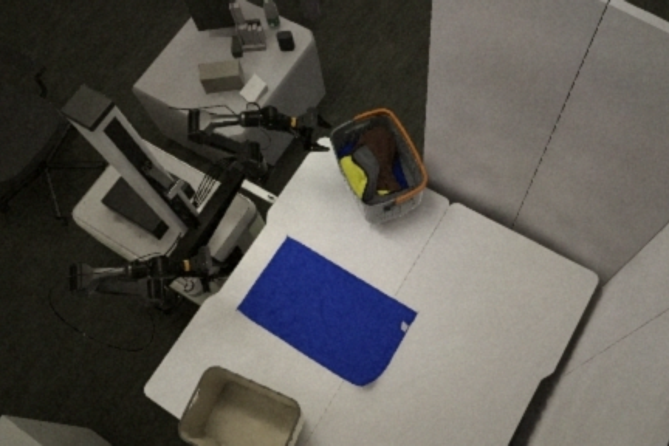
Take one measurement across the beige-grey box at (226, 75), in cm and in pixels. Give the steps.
Physical size ≈ 20.3 cm
Edge pixels: (199, 79), (244, 73)
Size in the image = √((244 - 199)² + (79 - 73)²) = 45 px
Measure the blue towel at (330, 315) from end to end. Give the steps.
Physical size ≈ 58.0 cm
Edge pixels: (260, 274), (394, 353)
Size in the image = √((394 - 260)² + (353 - 274)²) = 156 px
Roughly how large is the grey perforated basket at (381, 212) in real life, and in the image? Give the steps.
Physical size ≈ 40.9 cm
Edge pixels: (355, 116), (403, 213)
Size in the image = √((403 - 355)² + (213 - 116)²) = 108 px
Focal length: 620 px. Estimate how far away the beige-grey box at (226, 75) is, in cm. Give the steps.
Depth = focal length · physical size / size in the image = 620 · 20.3 / 45 = 279.7 cm
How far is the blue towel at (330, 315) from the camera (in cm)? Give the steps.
Depth = focal length · physical size / size in the image = 620 · 58.0 / 156 = 230.5 cm
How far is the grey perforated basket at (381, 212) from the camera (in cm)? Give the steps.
Depth = focal length · physical size / size in the image = 620 · 40.9 / 108 = 234.8 cm
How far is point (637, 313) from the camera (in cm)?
152.1
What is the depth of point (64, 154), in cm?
350.8
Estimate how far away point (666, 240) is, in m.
1.639
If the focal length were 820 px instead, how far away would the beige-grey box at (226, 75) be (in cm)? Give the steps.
Depth = focal length · physical size / size in the image = 820 · 20.3 / 45 = 369.9 cm
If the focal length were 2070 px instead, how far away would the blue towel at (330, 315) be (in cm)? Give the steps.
Depth = focal length · physical size / size in the image = 2070 · 58.0 / 156 = 769.6 cm
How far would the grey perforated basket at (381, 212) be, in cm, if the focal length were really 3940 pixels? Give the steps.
Depth = focal length · physical size / size in the image = 3940 · 40.9 / 108 = 1492.1 cm
